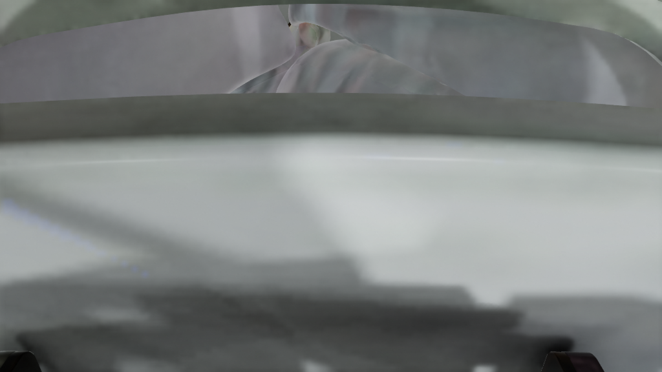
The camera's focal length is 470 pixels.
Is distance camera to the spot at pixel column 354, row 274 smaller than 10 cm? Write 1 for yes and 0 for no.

1

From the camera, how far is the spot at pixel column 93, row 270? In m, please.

Roughly 0.07 m from the viewpoint.

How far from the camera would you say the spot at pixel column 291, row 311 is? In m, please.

Estimated at 0.08 m.

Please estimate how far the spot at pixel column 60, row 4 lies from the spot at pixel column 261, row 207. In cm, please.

Somewhere around 11 cm.

